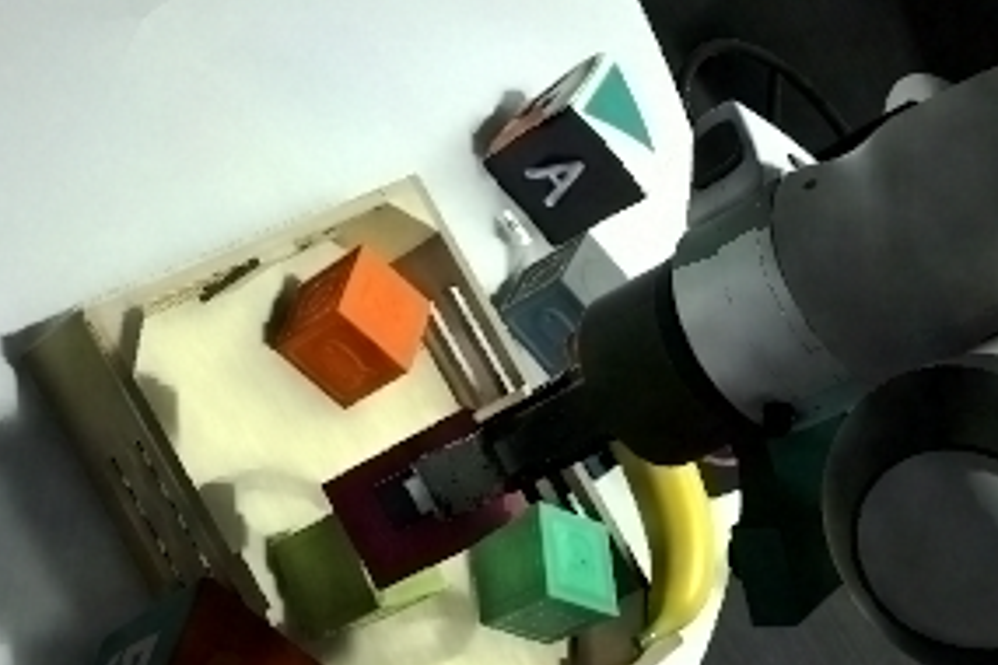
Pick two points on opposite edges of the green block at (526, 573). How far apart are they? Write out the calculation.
Physical size ≈ 7.3 cm
Opposite edges: (476, 580), (612, 563)
Size in pixels = √((612 − 476)² + (580 − 563)²) = 137 px
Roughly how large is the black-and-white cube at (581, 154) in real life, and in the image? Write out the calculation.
Physical size ≈ 10.6 cm
Opposite edges: (518, 207), (647, 99)
Size in pixels = √((647 − 518)² + (207 − 99)²) = 168 px
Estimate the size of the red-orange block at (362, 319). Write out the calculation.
Physical size ≈ 7.4 cm
Opposite edges: (308, 381), (401, 276)
Size in pixels = √((401 − 308)² + (381 − 276)²) = 140 px
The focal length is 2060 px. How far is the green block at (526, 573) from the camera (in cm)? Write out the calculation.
Distance from the camera = focal length × physical size / size in pixels = 2060 × 7.3 / 137 = 109.8 cm
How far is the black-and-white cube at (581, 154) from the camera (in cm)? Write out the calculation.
Distance from the camera = focal length × physical size / size in pixels = 2060 × 10.6 / 168 = 130.0 cm
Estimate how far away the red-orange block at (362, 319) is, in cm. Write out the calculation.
Distance from the camera = focal length × physical size / size in pixels = 2060 × 7.4 / 140 = 108.9 cm
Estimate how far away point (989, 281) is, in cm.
67.4
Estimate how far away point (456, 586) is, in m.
1.104
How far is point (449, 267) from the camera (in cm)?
114.2
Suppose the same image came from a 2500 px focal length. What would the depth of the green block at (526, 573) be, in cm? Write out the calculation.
Distance from the camera = focal length × physical size / size in pixels = 2500 × 7.3 / 137 = 133.2 cm
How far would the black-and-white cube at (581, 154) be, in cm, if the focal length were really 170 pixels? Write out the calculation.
Distance from the camera = focal length × physical size / size in pixels = 170 × 10.6 / 168 = 10.7 cm
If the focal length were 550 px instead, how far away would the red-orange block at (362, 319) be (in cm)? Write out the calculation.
Distance from the camera = focal length × physical size / size in pixels = 550 × 7.4 / 140 = 29.1 cm
